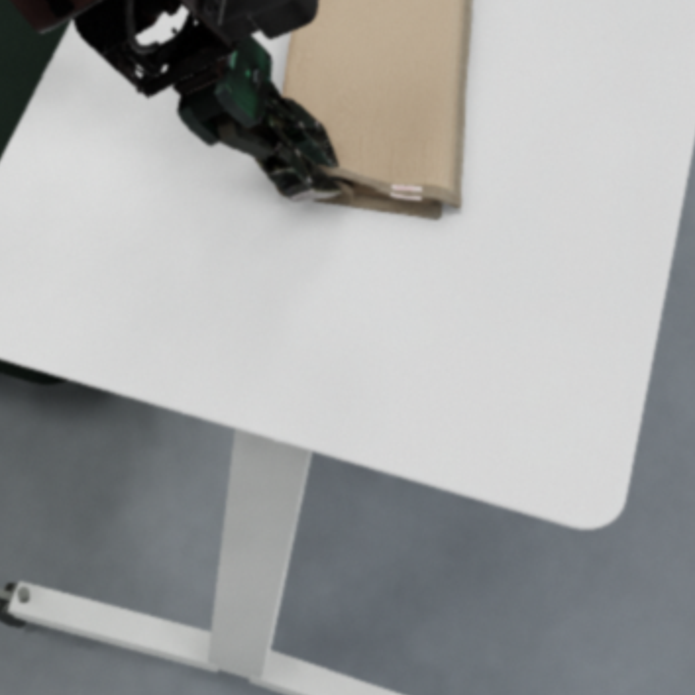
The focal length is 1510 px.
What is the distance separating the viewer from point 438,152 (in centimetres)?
139.3

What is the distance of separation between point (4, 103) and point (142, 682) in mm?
774

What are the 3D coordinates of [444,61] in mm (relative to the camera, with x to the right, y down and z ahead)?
(92, -271, 1455)

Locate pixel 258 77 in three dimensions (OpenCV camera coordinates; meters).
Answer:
(-0.074, -0.222, 1.257)

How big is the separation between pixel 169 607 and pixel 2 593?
21.9 cm

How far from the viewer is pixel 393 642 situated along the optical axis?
1.977m

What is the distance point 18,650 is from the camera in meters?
1.893

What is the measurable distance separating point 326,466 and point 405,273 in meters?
0.821

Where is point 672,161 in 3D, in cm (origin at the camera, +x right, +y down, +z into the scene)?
(30.4, -17.3, 143.7)

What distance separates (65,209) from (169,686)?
2.624 feet

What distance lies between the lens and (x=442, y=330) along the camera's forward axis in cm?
129.8

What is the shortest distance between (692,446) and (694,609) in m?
0.263

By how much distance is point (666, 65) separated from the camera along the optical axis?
1506mm

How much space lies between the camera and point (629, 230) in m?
1.385

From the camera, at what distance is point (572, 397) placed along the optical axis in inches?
50.25

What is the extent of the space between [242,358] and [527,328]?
0.819 feet

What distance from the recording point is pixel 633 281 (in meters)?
1.353

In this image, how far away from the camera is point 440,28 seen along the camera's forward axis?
58.24 inches

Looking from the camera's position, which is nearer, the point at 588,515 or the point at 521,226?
the point at 588,515
